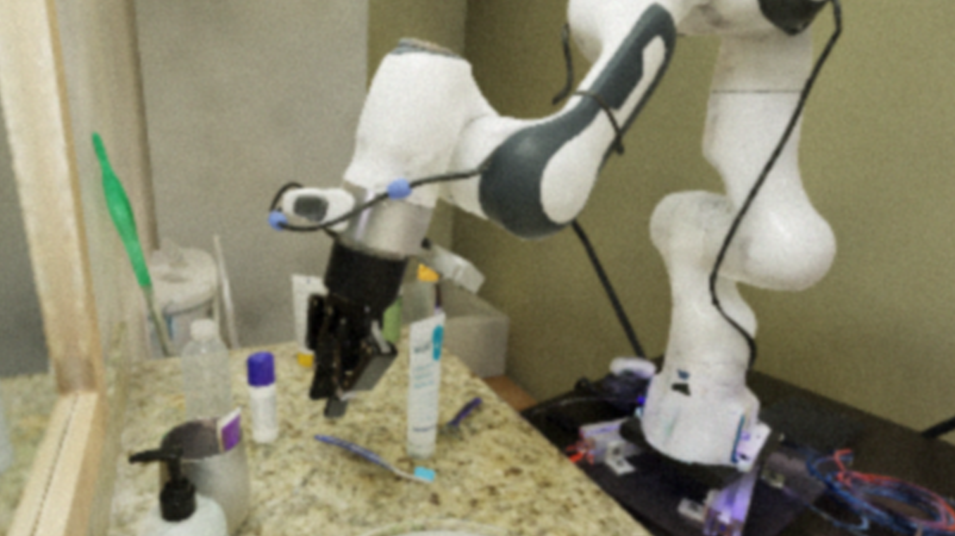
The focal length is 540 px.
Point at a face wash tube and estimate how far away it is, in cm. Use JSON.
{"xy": [427, 351], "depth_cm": 67.5}
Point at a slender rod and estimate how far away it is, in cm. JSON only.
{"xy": [125, 227], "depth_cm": 86.1}
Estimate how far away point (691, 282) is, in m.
0.79
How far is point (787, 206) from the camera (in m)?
0.67
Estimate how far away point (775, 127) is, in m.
0.67
